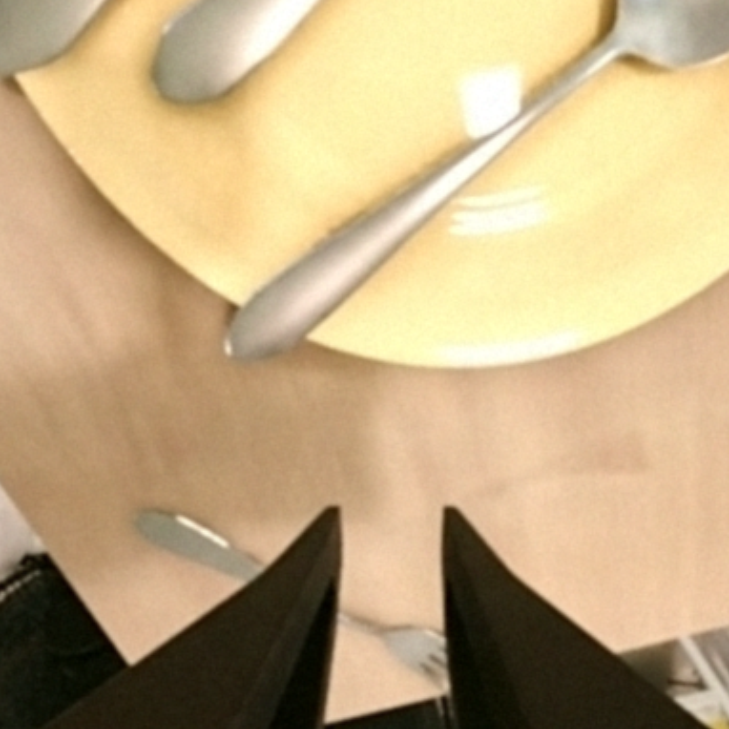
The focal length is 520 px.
Depth estimate for the silver fork located at column 168, row 533, please. Use centimeters. Number only.
19.9
If I'm looking through this camera, how far away is point column 298, row 640 (centimeters)? Number only.
7.1
the depth at point column 521, row 363 (centimeters)? Number only.
17.7
From the camera, how far is point column 14, row 249 (centimeters)? Number only.
16.2
hey which is further back, point column 71, row 214 or point column 193, row 521
point column 193, row 521
Using depth, how far is point column 14, row 249 from point column 298, row 640 (centimeters)? Number only.
14.5
Measure how far point column 136, row 140 and point column 521, row 27 are from each other. Use centimeters. Number only.
10.1
what is distance between point column 71, row 214 and the silver fork located at column 168, row 533
Use centimeters. Number only.
11.4
